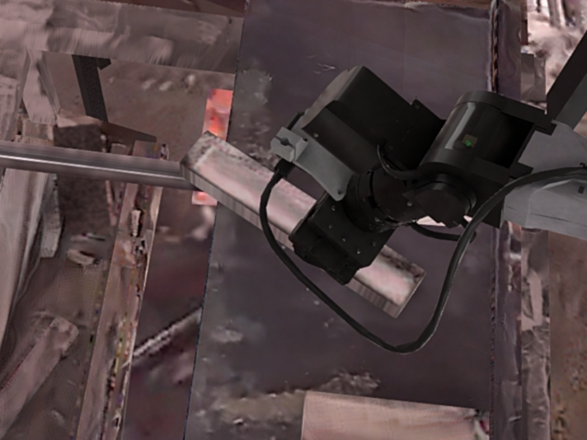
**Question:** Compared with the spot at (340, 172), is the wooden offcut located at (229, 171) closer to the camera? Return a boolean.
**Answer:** false

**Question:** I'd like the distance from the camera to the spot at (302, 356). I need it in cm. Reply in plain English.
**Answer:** It's about 87.2 centimetres away.

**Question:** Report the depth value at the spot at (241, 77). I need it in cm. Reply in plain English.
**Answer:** Approximately 99.5 centimetres.

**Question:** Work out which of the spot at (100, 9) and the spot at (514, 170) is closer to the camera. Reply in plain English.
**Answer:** That's the spot at (514, 170).

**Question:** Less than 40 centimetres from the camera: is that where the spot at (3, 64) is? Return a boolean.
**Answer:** false

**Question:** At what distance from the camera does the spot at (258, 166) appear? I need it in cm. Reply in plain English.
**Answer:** It's about 91.7 centimetres away.

